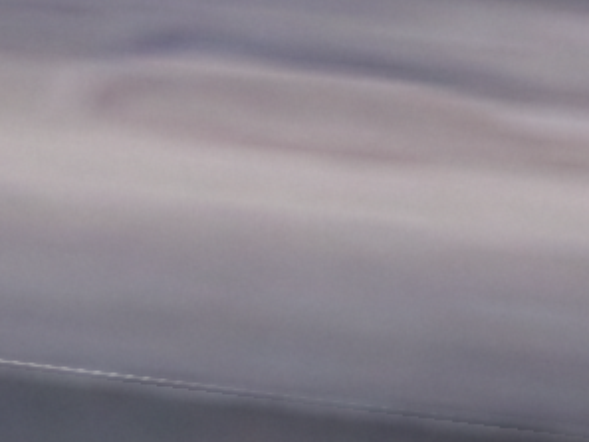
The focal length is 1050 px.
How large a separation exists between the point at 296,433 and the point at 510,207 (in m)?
0.019

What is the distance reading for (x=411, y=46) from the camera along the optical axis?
0.241 ft

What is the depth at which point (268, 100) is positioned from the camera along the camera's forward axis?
68 mm

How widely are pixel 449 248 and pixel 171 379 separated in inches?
0.70

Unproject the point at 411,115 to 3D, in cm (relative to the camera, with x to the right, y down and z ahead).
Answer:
(0.8, -0.7, 6.8)

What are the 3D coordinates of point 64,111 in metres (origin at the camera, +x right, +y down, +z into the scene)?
(-0.015, -0.007, 0.066)

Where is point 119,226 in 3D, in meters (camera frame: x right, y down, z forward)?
(-0.010, 0.000, 0.059)

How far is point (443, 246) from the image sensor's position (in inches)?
2.35

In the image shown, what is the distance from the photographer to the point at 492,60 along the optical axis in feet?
0.239

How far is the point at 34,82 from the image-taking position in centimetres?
6.8

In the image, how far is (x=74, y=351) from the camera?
0.173ft

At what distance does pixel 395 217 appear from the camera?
0.201 feet

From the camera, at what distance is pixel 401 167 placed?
0.064 meters

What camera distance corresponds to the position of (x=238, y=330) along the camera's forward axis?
55mm
